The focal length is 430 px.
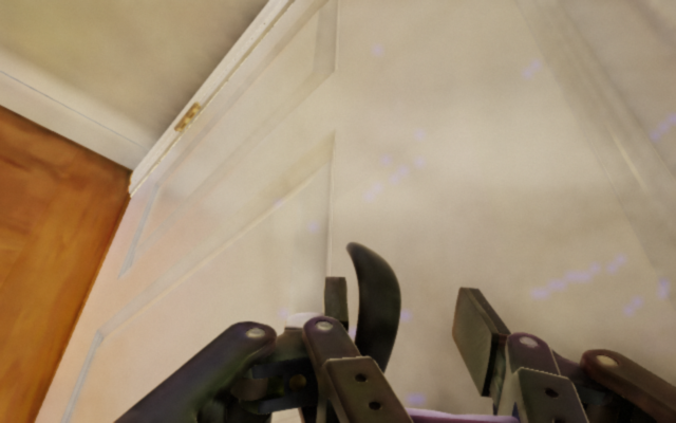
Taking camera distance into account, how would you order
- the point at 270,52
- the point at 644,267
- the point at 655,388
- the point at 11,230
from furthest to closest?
the point at 11,230 → the point at 270,52 → the point at 644,267 → the point at 655,388

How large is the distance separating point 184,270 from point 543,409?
1.771ft

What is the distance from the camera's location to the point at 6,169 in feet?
3.21

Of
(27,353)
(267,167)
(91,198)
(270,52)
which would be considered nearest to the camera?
(267,167)

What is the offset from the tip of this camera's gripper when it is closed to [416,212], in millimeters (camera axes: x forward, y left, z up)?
(90, -24, 37)

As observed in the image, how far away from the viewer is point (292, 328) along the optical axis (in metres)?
0.13

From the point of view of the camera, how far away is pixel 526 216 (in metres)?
0.20

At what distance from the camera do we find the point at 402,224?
0.860 ft

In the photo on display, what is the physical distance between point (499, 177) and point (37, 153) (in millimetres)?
1162

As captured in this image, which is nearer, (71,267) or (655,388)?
(655,388)

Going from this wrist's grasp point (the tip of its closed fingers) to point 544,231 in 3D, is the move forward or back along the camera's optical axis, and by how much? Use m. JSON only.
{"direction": "forward", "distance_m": 0.021}

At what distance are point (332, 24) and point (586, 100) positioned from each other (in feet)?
1.39

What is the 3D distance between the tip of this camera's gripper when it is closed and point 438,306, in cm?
5.4

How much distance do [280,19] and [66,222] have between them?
0.70 meters

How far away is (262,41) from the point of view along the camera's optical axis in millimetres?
795

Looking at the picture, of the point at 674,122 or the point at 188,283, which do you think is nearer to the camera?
the point at 674,122

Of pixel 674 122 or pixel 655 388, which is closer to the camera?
pixel 655 388

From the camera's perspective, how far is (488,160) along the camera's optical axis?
23.3 cm

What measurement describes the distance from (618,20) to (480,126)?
0.08m

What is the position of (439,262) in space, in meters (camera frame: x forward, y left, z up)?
(0.226, -0.054, -0.027)

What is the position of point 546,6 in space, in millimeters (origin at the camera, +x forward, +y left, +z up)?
(265, -129, 126)

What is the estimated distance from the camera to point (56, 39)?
0.90 metres

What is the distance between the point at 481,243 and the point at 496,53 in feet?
0.43

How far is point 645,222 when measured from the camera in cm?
16.2

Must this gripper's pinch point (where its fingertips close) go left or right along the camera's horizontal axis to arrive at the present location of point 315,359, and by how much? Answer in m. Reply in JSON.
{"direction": "left", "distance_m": 0.029}

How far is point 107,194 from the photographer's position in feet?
3.68

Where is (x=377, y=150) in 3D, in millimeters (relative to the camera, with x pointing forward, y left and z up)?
(322, -30, 45)
